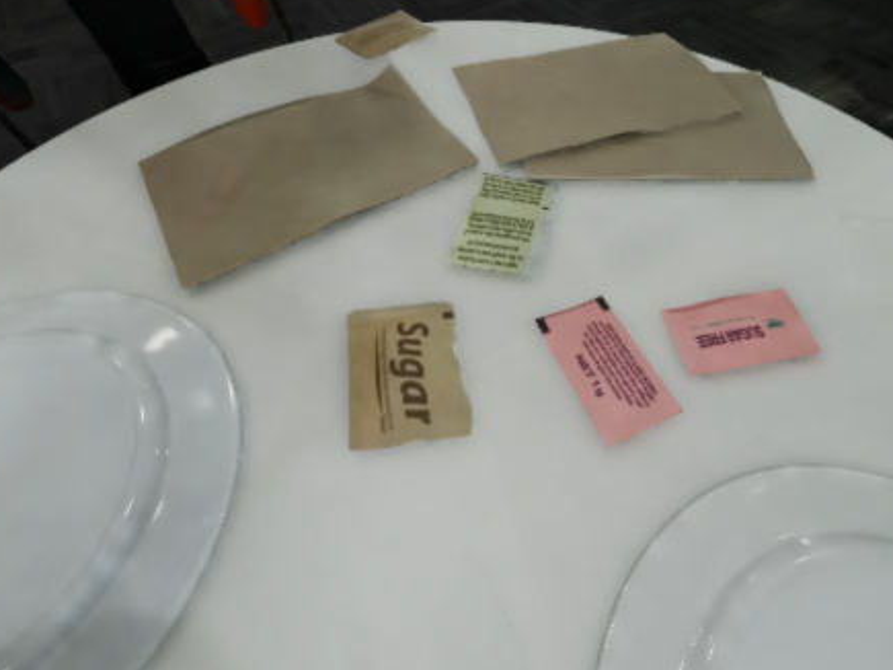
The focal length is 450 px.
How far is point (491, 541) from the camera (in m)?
0.159
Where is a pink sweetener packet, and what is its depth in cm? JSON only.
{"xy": [758, 333], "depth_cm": 19.9}
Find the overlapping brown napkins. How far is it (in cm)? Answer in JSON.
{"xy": [538, 101], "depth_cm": 28.8}
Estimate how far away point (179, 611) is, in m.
0.146
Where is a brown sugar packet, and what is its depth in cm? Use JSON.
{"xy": [421, 397], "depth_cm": 18.0}
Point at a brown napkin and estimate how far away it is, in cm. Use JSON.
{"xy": [245, 218], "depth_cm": 23.6}
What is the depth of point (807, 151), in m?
0.272
